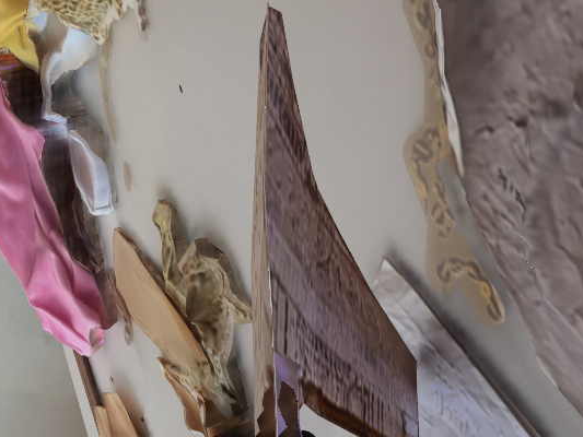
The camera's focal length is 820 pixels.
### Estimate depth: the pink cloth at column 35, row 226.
Roughly 63.7 cm

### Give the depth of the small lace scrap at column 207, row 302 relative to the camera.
Roughly 45.5 cm

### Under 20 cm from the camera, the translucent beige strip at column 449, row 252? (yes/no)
No

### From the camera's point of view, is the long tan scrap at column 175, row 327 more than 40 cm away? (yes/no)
Yes

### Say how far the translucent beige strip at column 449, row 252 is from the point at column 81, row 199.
Roughly 39.5 cm

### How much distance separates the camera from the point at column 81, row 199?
Roughly 61.3 cm

